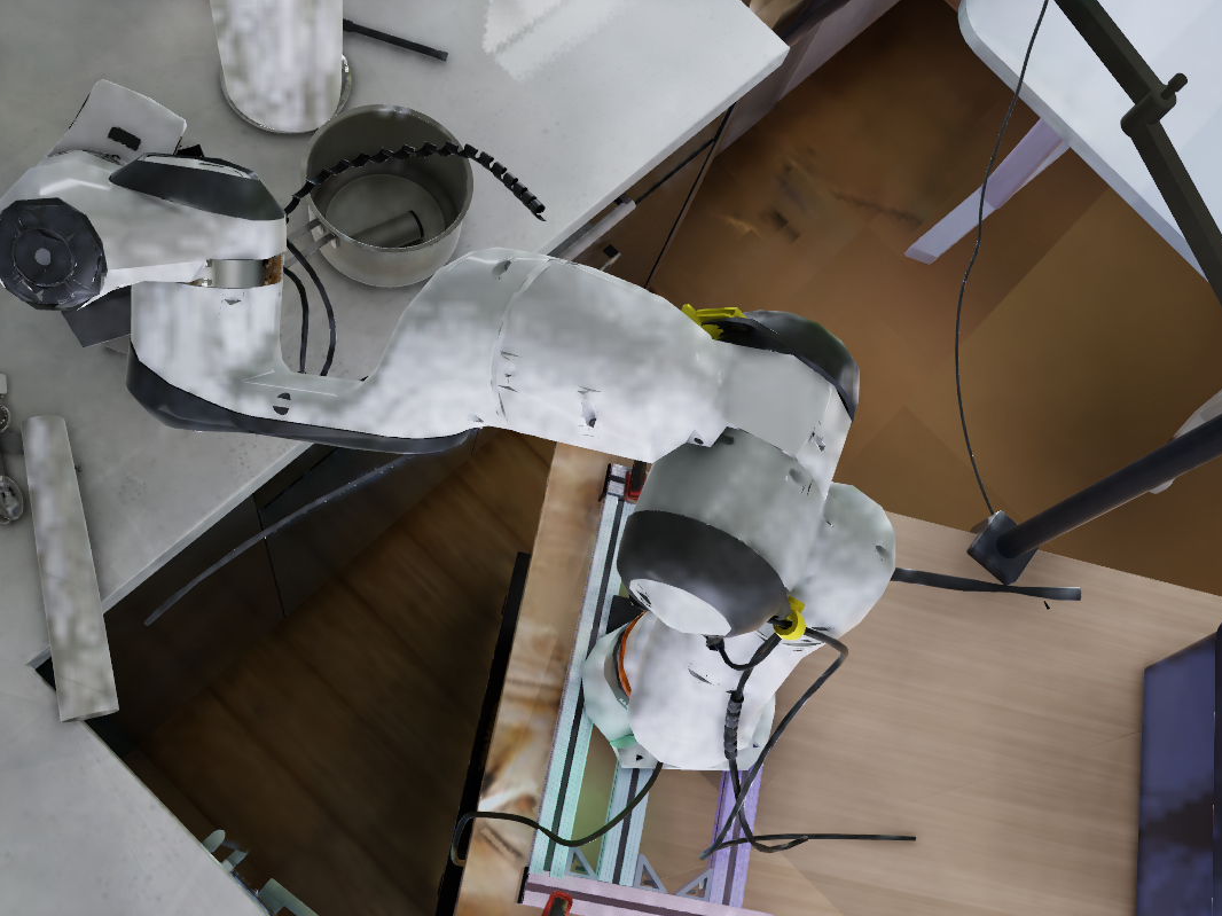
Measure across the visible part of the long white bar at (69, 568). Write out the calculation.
Actual size ≈ 28.5 cm
Edge pixels: (48, 415), (90, 718)
Size in pixels = sqrt((90 - 48)^2 + (718 - 415)^2) = 306 px
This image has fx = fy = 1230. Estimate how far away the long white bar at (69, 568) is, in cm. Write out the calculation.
Distance = focal length * actual size / size in pixels = 1230 * 28.5 / 306 = 114.6 cm
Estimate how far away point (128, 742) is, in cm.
176.3
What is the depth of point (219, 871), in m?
1.108
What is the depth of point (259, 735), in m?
2.005
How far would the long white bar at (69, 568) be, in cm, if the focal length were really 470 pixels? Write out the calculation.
Distance = focal length * actual size / size in pixels = 470 * 28.5 / 306 = 43.8 cm
